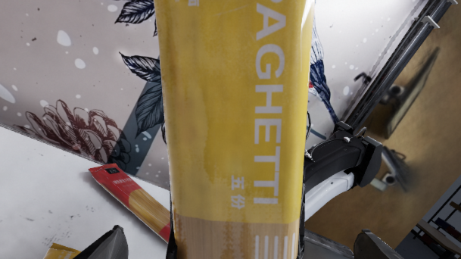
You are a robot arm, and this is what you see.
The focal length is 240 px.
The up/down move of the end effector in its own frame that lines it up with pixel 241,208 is 0.7 in down.
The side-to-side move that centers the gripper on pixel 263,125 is 0.4 in right.
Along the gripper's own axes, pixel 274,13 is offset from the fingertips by 0.6 in right, 3.1 in up and 2.2 in forward.
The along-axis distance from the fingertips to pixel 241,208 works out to 1.3 in.
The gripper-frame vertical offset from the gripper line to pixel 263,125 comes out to 1.1 in up.
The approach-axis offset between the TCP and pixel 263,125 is 1.8 in.
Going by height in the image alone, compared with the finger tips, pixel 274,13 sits higher.
